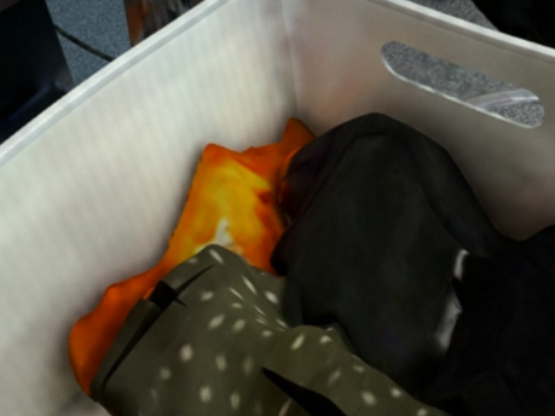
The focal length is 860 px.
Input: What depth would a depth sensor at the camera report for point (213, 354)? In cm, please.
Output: 41.3
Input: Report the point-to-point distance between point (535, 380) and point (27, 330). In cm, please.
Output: 26.6
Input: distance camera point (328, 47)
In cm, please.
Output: 54.0
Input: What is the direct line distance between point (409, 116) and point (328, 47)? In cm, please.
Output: 6.7
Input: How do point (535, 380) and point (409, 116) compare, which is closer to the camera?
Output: point (535, 380)
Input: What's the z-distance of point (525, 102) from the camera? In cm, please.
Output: 128.6
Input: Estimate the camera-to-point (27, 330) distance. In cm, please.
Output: 46.6
